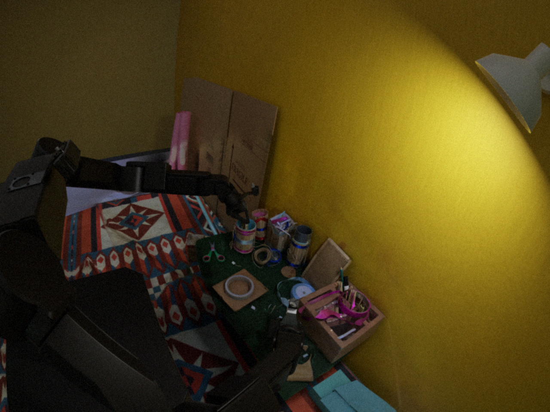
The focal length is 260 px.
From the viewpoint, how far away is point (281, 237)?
995 mm

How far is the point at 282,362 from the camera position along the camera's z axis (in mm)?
473

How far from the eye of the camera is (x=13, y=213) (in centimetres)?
25.2

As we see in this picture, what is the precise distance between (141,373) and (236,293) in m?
0.570

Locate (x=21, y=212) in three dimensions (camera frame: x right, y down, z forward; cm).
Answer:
(-37.5, 0.9, 25.8)

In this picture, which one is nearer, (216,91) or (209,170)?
(216,91)

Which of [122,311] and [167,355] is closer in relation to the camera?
[167,355]

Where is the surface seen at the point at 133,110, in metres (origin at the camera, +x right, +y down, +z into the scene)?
(-1.340, -0.904, 2.128)

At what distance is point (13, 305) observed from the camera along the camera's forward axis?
17.4 cm

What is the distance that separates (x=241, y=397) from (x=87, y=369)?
0.784ft

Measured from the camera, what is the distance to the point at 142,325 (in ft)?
2.306

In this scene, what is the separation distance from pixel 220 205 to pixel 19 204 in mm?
1325

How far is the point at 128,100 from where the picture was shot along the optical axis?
6.702 feet

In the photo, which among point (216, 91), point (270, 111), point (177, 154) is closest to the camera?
point (270, 111)

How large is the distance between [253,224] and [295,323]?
17.22 inches

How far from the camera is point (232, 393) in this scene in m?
0.354

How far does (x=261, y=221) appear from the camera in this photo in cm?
103.8
